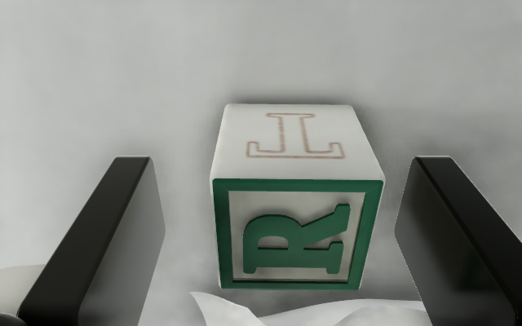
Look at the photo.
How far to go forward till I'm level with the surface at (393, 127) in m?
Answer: 0.014 m
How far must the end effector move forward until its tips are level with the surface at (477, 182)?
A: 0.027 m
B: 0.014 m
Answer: B
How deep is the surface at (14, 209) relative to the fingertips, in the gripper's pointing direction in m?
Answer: 0.016 m
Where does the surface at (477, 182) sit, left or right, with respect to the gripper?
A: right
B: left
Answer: A
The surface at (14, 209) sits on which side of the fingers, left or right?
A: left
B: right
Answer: A
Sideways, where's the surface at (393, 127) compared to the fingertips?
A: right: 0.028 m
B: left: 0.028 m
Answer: A
